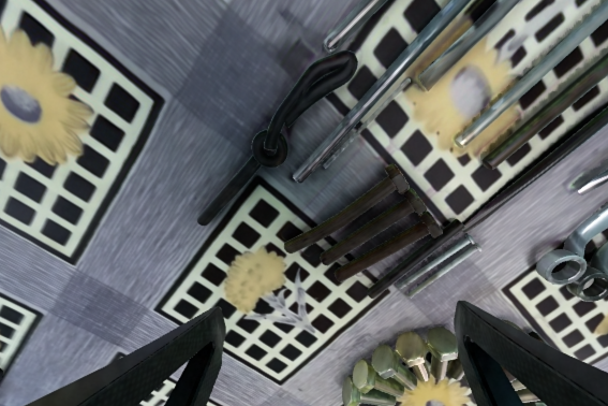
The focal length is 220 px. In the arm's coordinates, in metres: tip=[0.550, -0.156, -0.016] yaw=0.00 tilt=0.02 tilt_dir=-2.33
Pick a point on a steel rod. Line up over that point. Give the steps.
Steel rod: at (598, 14)
Where the gripper would land: (337, 253)
Error right in the picture ≈ 0.120 m
Error up in the picture ≈ 0.116 m
Picture right, in the arm's axes = (cos(yaw), sin(yaw)) = (cos(0.00), sin(0.00)) = (1.000, 0.000)
Picture up, in the arm's axes = (-sin(yaw), cos(yaw)) = (0.000, 1.000)
Move = error right × picture right + error up × picture up = 0.120 × (1.000, 0.000) + 0.116 × (0.000, 1.000) = (0.120, 0.116) m
Target = tip + move = (0.550, -0.156) + (0.120, 0.116) = (0.670, -0.040) m
Distance to move = √(0.120² + 0.116²) = 0.167 m
Lined up before moving (within 0.02 m)? 0.167 ≥ 0.02, so no
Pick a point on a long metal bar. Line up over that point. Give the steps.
Long metal bar: at (506, 4)
Where the gripper would land: (337, 253)
Error right in the picture ≈ 0.077 m
Error up in the picture ≈ 0.120 m
Picture right, in the arm's axes = (cos(yaw), sin(yaw)) = (cos(0.00), sin(0.00)) = (1.000, 0.000)
Picture up, in the arm's axes = (-sin(yaw), cos(yaw)) = (0.000, 1.000)
Move = error right × picture right + error up × picture up = 0.077 × (1.000, 0.000) + 0.120 × (0.000, 1.000) = (0.077, 0.120) m
Target = tip + move = (0.550, -0.156) + (0.077, 0.120) = (0.627, -0.036) m
Distance to move = √(0.077² + 0.120²) = 0.143 m
Lined up before moving (within 0.02 m)? 0.143 ≥ 0.02, so no
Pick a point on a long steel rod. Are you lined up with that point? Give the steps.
Long steel rod: at (438, 24)
Where the gripper would land: (337, 253)
Error right in the picture ≈ 0.049 m
Error up in the picture ≈ 0.115 m
Picture right, in the arm's axes = (cos(yaw), sin(yaw)) = (cos(0.00), sin(0.00)) = (1.000, 0.000)
Picture up, in the arm's axes = (-sin(yaw), cos(yaw)) = (0.000, 1.000)
Move = error right × picture right + error up × picture up = 0.049 × (1.000, 0.000) + 0.115 × (0.000, 1.000) = (0.049, 0.115) m
Target = tip + move = (0.550, -0.156) + (0.049, 0.115) = (0.599, -0.041) m
Distance to move = √(0.049² + 0.115²) = 0.125 m
Lined up (within 0.02 m)? 0.125 ≥ 0.02, so no
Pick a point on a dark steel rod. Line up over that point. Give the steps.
Dark steel rod: at (582, 85)
Where the gripper would land: (337, 253)
Error right in the picture ≈ 0.121 m
Error up in the picture ≈ 0.088 m
Picture right, in the arm's axes = (cos(yaw), sin(yaw)) = (cos(0.00), sin(0.00)) = (1.000, 0.000)
Picture up, in the arm's axes = (-sin(yaw), cos(yaw)) = (0.000, 1.000)
Move = error right × picture right + error up × picture up = 0.121 × (1.000, 0.000) + 0.088 × (0.000, 1.000) = (0.121, 0.088) m
Target = tip + move = (0.550, -0.156) + (0.121, 0.088) = (0.671, -0.068) m
Distance to move = √(0.121² + 0.088²) = 0.150 m
Lined up before moving (within 0.02 m)? 0.150 ≥ 0.02, so no
